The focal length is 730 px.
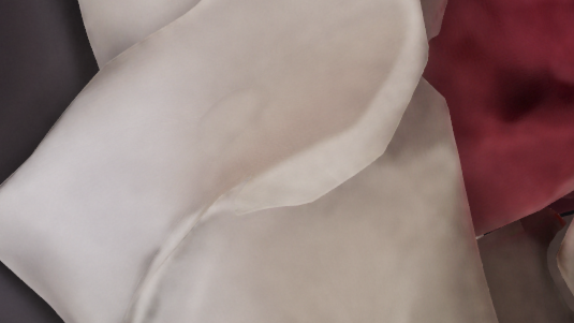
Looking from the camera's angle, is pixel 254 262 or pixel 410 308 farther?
pixel 410 308

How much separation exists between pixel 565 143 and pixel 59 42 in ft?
0.43

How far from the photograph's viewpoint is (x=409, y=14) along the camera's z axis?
144 millimetres

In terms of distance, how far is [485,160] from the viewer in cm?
18.8

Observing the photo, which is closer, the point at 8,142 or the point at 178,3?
the point at 178,3

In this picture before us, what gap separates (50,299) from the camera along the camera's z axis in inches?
7.22

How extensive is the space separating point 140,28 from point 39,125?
4.4cm

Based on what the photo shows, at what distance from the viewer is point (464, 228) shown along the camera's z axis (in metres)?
0.18

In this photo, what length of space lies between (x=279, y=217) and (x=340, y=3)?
0.161 ft

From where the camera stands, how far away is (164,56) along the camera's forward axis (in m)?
0.16

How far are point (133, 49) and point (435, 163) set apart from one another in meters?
0.07

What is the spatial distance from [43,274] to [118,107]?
0.154 ft

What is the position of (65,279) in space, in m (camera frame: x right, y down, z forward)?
(-0.053, 0.028, 0.176)

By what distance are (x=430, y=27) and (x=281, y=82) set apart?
0.150ft

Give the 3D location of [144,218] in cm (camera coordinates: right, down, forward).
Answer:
(-3.2, 1.3, 16.7)

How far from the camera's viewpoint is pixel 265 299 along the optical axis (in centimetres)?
17.7

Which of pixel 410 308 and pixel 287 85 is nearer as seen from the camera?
pixel 287 85

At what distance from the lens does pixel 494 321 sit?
191mm

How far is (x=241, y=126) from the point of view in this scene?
0.543 ft

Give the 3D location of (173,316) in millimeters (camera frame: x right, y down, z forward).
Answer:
(-26, 36, 170)

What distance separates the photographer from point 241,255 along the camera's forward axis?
168 millimetres
